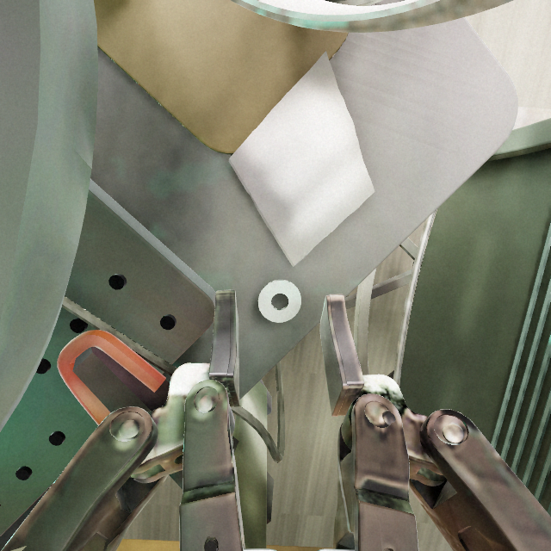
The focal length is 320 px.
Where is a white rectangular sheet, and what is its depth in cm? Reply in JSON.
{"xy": [308, 138], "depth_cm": 12.9}
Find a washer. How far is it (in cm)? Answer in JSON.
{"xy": [263, 306], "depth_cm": 14.3}
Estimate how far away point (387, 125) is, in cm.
13.2
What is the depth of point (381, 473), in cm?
7.3
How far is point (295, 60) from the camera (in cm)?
12.4
